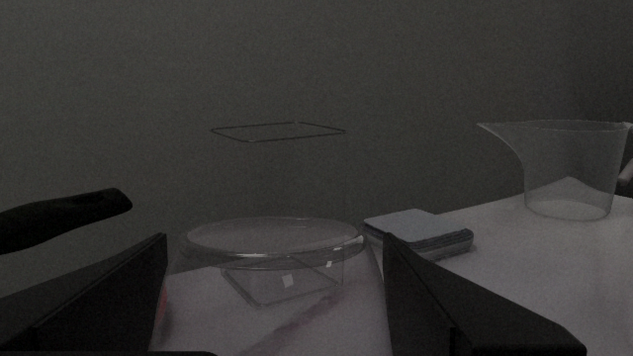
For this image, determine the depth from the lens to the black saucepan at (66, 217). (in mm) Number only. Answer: 266
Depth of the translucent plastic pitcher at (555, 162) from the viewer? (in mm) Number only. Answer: 724
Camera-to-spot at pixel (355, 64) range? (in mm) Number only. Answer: 1480
